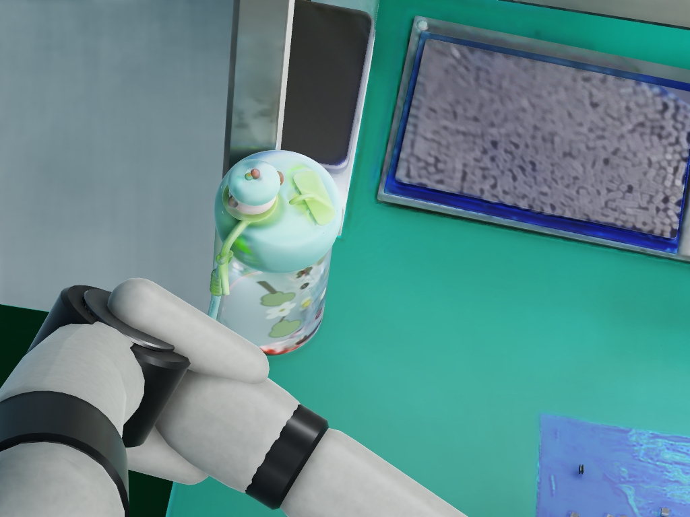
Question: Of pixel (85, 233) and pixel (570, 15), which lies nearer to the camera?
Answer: pixel (570, 15)

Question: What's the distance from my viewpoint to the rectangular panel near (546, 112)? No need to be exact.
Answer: 2.1 meters

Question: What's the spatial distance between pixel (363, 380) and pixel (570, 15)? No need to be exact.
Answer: 0.4 meters

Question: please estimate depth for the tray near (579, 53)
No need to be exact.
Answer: 2.1 meters

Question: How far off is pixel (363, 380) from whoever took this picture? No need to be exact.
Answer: 1.9 meters

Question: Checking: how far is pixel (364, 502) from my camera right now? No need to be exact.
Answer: 1.5 meters

